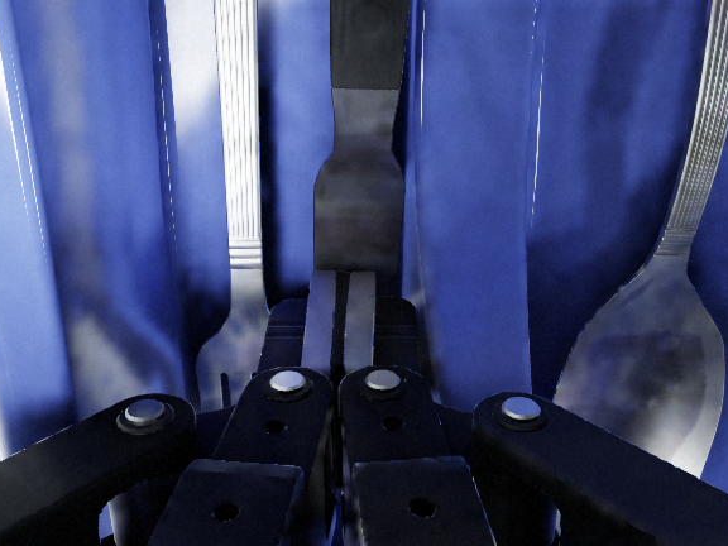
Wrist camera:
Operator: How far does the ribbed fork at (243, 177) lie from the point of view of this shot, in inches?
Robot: Roughly 5.3 in
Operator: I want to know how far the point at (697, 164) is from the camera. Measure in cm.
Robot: Roughly 13.7 cm
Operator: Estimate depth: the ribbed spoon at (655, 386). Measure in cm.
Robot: Roughly 16.4 cm
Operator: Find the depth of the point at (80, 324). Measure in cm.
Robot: Roughly 11.0 cm
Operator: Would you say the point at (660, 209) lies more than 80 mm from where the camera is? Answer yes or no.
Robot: Yes
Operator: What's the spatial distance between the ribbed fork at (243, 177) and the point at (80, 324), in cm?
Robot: Roughly 3.8 cm
